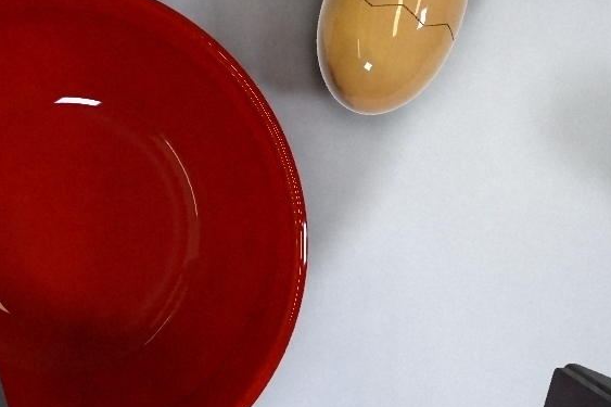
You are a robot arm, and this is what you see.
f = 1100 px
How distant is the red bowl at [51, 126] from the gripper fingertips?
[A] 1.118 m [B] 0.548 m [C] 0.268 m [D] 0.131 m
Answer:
C
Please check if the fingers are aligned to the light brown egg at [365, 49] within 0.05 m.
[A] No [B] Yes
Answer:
A
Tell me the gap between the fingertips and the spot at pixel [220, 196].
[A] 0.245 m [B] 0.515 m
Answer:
A
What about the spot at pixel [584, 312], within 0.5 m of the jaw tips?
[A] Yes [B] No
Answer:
A
